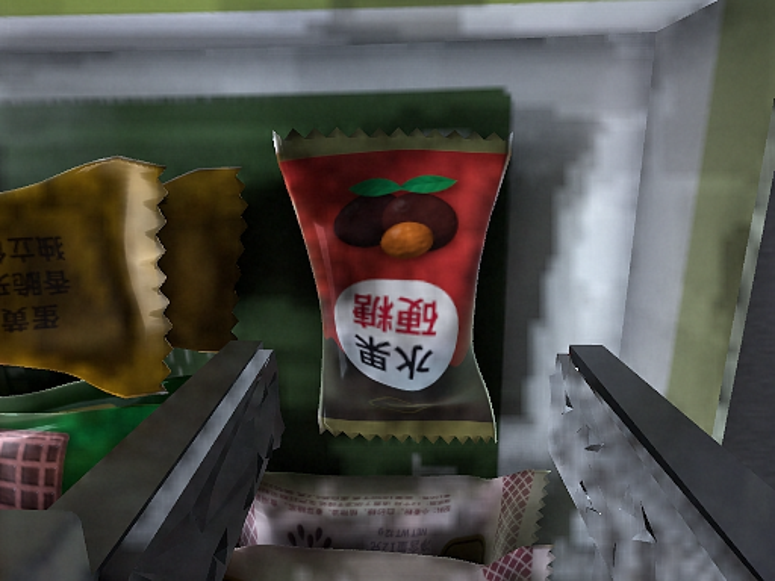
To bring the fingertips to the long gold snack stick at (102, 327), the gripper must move 0.049 m left, 0.006 m up and 0.010 m forward.
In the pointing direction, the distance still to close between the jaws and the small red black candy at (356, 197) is 0.031 m.
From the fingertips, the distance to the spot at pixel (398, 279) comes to 0.033 m.
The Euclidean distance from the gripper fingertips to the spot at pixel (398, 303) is 0.031 m.
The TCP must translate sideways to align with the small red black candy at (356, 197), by 0.010 m left.
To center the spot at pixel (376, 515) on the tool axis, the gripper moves 0.007 m left and 0.044 m down.
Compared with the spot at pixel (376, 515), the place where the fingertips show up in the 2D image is higher.
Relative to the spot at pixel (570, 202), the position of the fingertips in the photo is lower.
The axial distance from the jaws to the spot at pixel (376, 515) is 0.029 m.
